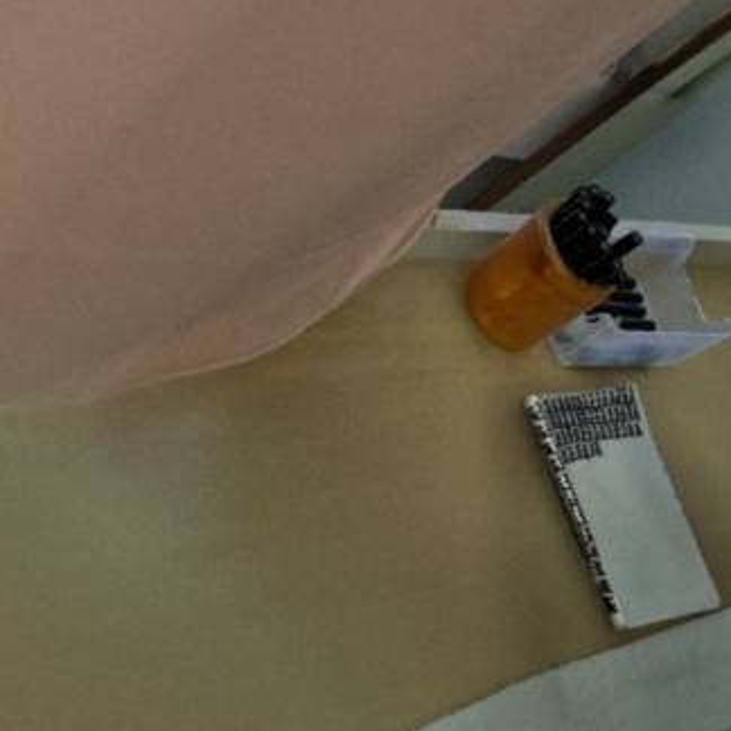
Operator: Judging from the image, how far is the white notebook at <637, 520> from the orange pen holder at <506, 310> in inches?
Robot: ~8.5 inches
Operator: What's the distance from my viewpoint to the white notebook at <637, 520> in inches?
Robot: ~46.2 inches
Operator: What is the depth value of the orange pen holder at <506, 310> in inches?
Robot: ~45.1 inches
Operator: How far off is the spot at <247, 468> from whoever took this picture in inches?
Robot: ~36.9 inches
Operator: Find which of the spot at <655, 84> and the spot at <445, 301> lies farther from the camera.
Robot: The spot at <655, 84>
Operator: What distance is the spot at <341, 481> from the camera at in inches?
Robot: ~38.9 inches
